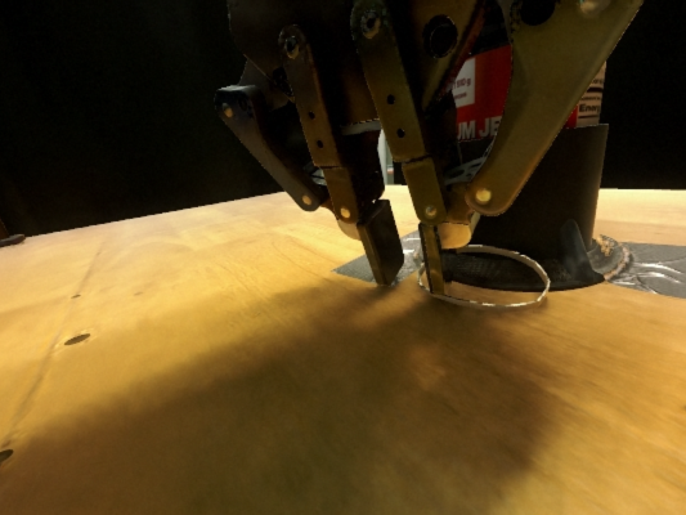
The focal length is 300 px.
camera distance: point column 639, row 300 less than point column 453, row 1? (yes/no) No
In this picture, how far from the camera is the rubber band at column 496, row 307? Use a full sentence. The rubber band at column 496, row 307 appears at a camera distance of 11.2 centimeters.
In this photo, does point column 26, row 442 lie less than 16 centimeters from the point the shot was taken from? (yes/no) Yes
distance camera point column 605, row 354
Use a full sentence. The range from the camera to point column 605, row 354 is 8.4 centimeters.
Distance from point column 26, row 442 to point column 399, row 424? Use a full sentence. In the real scene, point column 399, row 424 and point column 26, row 442 are separated by 10.7 centimeters, point to point.
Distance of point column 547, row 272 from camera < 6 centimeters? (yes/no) No
